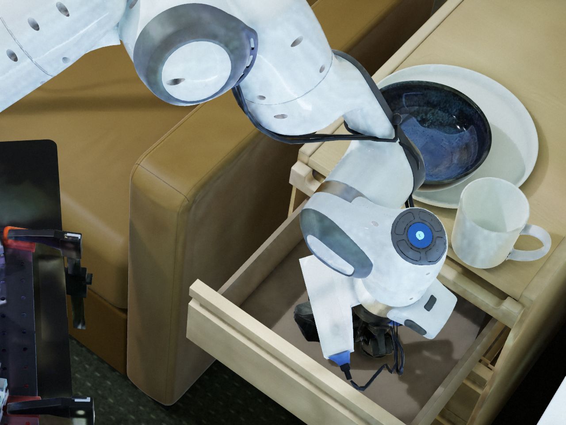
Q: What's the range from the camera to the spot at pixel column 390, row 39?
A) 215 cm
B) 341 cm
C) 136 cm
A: A) 215 cm
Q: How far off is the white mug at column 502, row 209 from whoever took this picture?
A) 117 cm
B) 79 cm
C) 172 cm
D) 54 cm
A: C) 172 cm
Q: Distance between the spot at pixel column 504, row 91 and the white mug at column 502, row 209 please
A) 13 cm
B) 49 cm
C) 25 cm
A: C) 25 cm
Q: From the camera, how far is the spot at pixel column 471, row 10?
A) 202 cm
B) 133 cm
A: A) 202 cm
